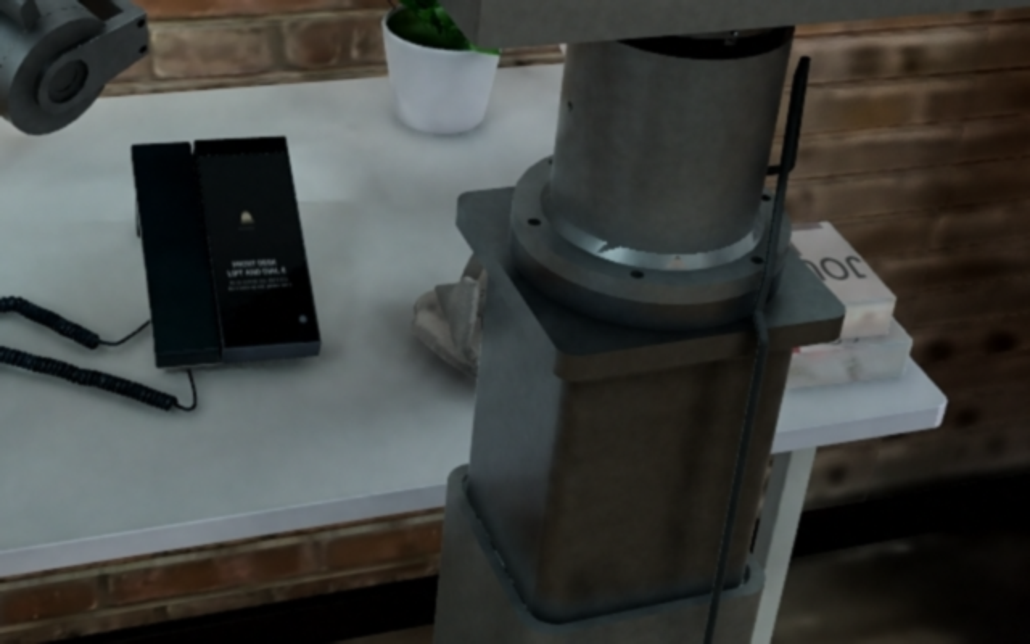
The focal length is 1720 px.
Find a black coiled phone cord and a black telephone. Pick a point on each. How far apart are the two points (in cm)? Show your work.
Black coiled phone cord: at (45, 364), depth ≈ 122.8 cm
Black telephone: at (177, 316), depth ≈ 124.4 cm
Difference in the image plane ≈ 9.7 cm
Depth difference = 124.4 - 122.8 = 1.6 cm
Total distance = sqrt(difference in the image plane^2 + depth difference^2) = sqrt(9.7^2 + 1.6^2) = 9.8 cm
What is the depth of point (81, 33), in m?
0.811
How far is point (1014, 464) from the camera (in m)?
2.365
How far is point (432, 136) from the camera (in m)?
1.588
